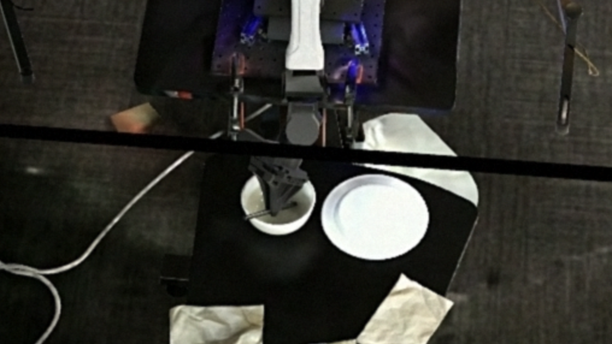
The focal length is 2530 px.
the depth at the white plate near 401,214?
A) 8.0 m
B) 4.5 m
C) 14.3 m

B) 4.5 m

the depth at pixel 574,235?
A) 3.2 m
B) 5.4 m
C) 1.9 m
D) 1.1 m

B) 5.4 m

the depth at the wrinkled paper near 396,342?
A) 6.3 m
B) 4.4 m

B) 4.4 m

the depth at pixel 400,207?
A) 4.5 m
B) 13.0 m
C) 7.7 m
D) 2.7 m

A) 4.5 m

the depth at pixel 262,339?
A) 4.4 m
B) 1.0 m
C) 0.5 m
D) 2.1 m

A) 4.4 m

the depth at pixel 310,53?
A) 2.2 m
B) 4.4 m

B) 4.4 m

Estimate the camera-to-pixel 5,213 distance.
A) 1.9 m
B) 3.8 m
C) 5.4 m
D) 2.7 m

C) 5.4 m

